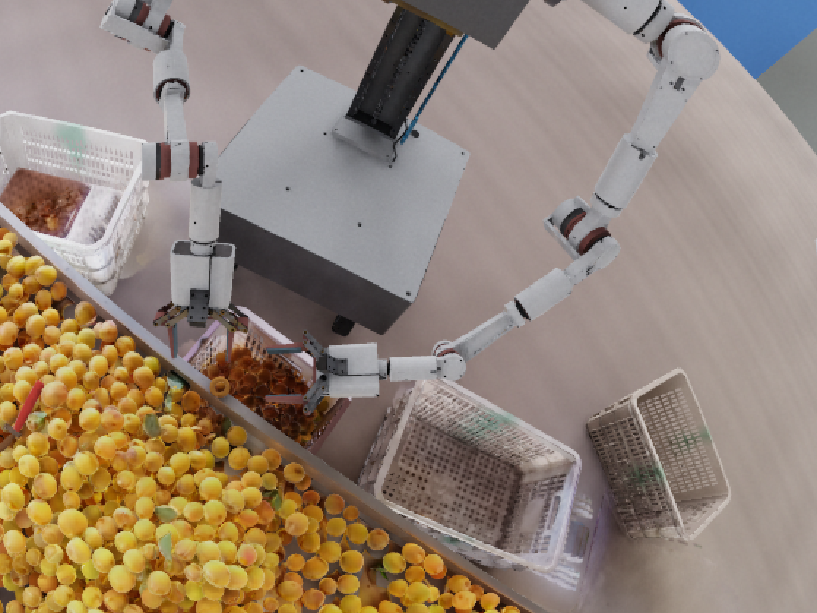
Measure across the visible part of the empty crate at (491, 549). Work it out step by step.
Real span ≈ 56.2 cm
Edge pixels: (380, 425), (566, 530)
Span in pixels = √((566 - 380)² + (530 - 425)²) = 214 px
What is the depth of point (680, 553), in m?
1.720
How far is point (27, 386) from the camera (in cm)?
68.1
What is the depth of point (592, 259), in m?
0.847
